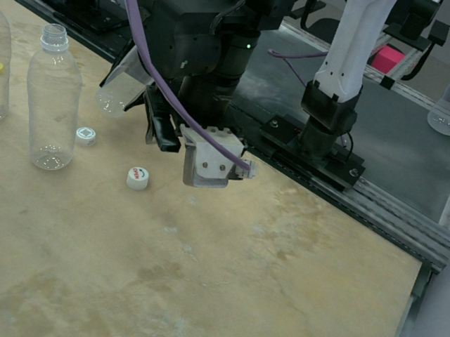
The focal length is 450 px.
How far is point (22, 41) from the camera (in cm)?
87.8
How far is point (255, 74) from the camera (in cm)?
104.1
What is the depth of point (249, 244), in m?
0.654
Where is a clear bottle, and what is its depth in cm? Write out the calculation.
Position in the image: (45, 69)
Edges: (28, 96), (79, 96)
Size in pixels = 79 - 28 = 51 px
True size ≈ 6.2 cm
Distance = focal length * true size / size in pixels = 450 * 6.2 / 51 = 54.7 cm
